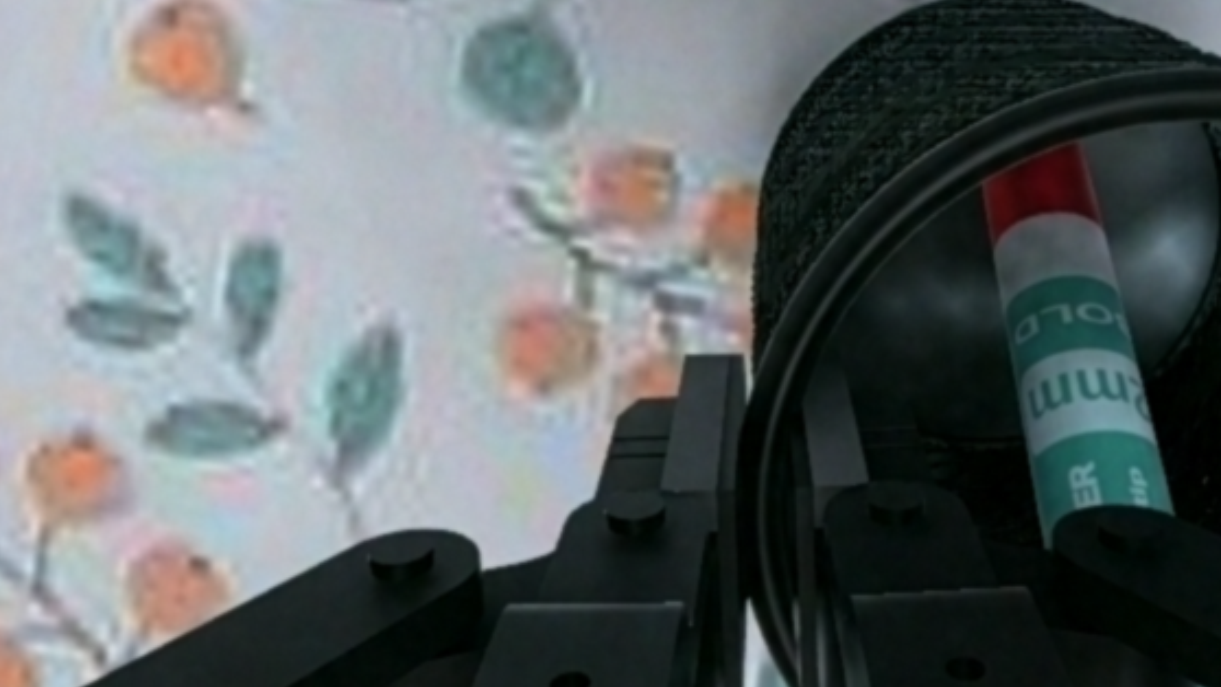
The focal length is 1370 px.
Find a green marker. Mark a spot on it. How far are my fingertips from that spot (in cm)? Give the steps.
Where the fingertips would meet: at (766, 457), depth ~ 15.3 cm
Green marker: at (1086, 418), depth ~ 17.0 cm
Ahead = object depth - fingertip depth = 17.0 - 15.3 = 1.7 cm
Right of the fingertips ~ 4.0 cm
Down from the fingertips ~ -0.1 cm
Total distance = sqrt(ahead**2 + right**2 + down**2) = sqrt(1.7**2 + 4.0**2 + (-0.1)**2) = 4.3 cm
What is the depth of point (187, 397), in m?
0.273
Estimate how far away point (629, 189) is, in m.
0.267
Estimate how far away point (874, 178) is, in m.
0.149
